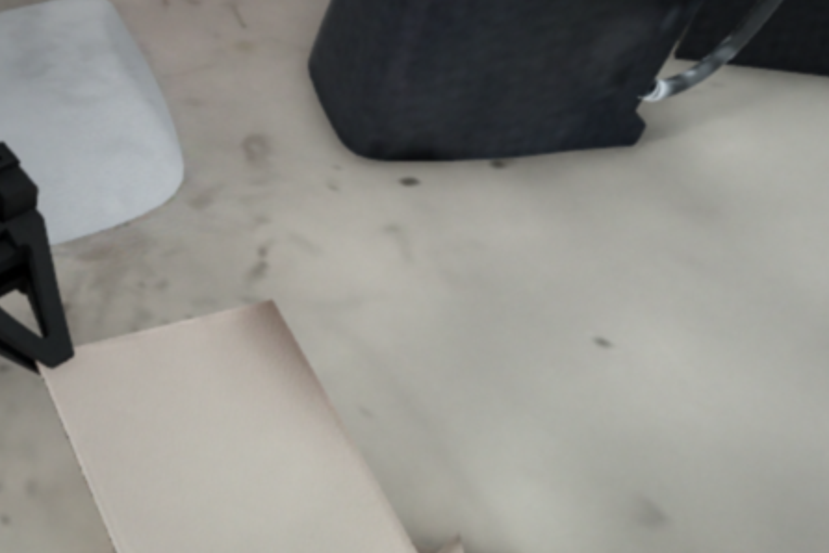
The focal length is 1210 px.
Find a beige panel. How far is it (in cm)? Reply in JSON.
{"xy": [216, 488], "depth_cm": 58.3}
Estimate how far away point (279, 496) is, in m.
0.59
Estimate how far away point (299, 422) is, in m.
0.61
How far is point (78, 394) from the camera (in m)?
0.59
